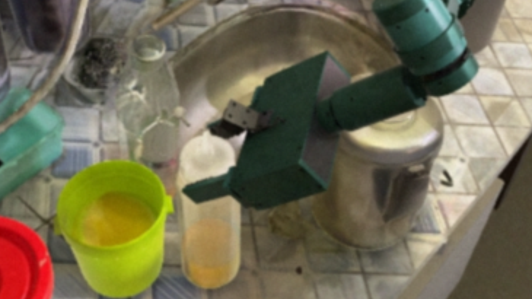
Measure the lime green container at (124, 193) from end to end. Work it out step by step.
Actual span ≈ 16.3 cm
Edges: (83, 170), (155, 279)
Span in pixels = √((155 - 83)² + (279 - 170)²) = 131 px
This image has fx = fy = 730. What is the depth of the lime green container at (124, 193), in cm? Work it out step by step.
Depth = focal length × actual span / span in pixels = 730 × 16.3 / 131 = 90.8 cm
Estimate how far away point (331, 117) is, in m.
0.687
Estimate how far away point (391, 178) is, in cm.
84.2
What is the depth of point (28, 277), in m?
0.743
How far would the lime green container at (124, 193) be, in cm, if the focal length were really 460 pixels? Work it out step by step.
Depth = focal length × actual span / span in pixels = 460 × 16.3 / 131 = 57.2 cm
